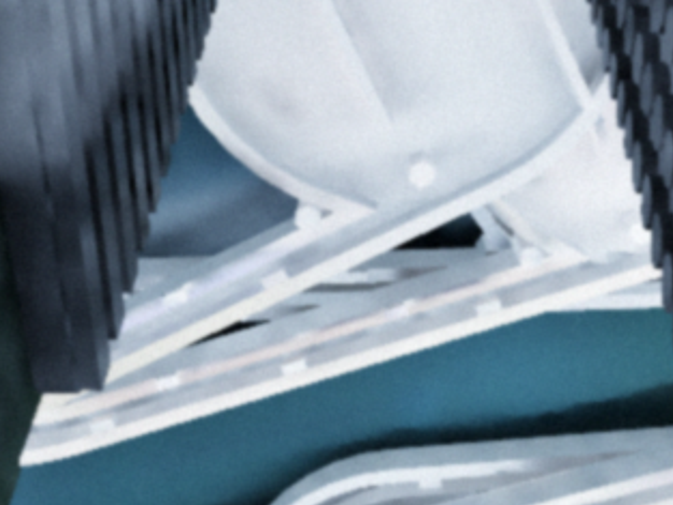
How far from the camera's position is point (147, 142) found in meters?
0.08

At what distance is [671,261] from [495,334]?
159mm

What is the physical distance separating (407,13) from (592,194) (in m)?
0.04

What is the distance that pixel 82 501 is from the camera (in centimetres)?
23.7

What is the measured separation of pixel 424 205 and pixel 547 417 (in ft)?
0.20

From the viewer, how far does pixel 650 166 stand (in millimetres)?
79

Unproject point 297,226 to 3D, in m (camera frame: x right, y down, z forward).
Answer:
(-0.005, -0.003, 0.186)

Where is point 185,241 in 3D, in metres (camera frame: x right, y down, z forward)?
(-0.025, -0.002, 0.226)

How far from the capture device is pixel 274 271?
18.5 centimetres

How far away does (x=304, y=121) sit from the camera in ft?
0.61

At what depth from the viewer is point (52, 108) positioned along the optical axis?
6.0 cm

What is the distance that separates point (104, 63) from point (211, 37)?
118 millimetres

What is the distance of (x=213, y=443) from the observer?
0.23m

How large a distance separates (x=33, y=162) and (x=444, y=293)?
0.464 feet

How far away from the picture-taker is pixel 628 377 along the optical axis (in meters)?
0.23

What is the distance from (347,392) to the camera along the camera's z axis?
9.09 inches

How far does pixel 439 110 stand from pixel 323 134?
16 mm

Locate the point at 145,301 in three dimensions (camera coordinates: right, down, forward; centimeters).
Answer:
(-2.6, 0.7, 18.8)
